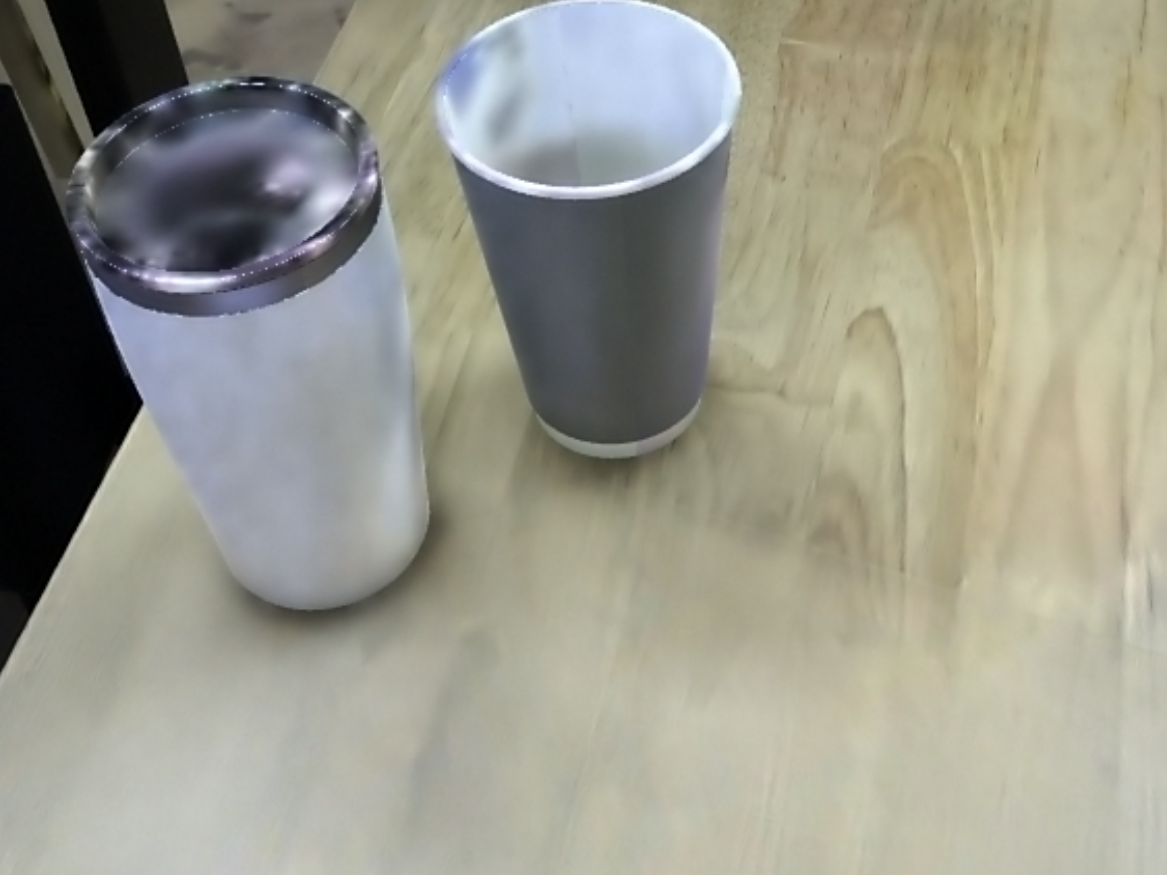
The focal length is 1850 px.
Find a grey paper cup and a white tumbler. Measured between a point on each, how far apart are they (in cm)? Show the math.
Grey paper cup: pixel (616, 345), depth ≈ 57.6 cm
White tumbler: pixel (309, 484), depth ≈ 53.5 cm
Gap in the image plane ≈ 9.6 cm
Depth gap = 57.6 - 53.5 = 4.1 cm
Straight-line distance = √(gap in the image plane² + depth gap²) = √(9.6² + 4.1²) = 10.4 cm
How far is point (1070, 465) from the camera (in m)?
0.618
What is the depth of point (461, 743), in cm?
55.5
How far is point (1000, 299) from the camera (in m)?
0.672
